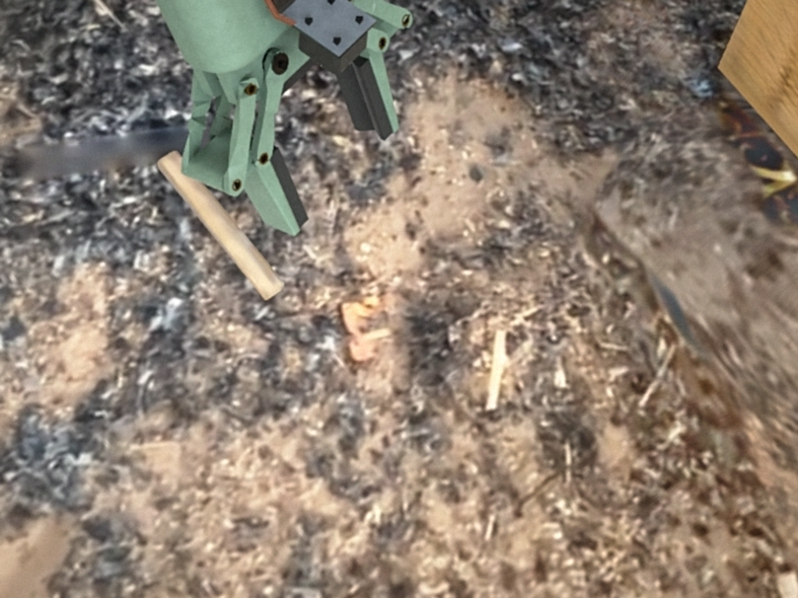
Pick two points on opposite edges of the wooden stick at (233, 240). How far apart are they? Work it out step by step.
True size: about 11.9 cm
Edge pixels: (164, 156), (276, 293)
Size in pixels = sqrt((276 - 164)^2 + (293 - 156)^2) = 177 px
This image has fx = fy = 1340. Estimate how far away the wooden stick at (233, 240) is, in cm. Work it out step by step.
Distance = focal length * true size / size in pixels = 1340 * 11.9 / 177 = 90.1 cm
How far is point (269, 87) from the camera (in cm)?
62.0
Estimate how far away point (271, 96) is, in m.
0.62
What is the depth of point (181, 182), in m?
0.86
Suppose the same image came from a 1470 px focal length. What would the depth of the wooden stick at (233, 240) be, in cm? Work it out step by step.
Distance = focal length * true size / size in pixels = 1470 * 11.9 / 177 = 98.8 cm
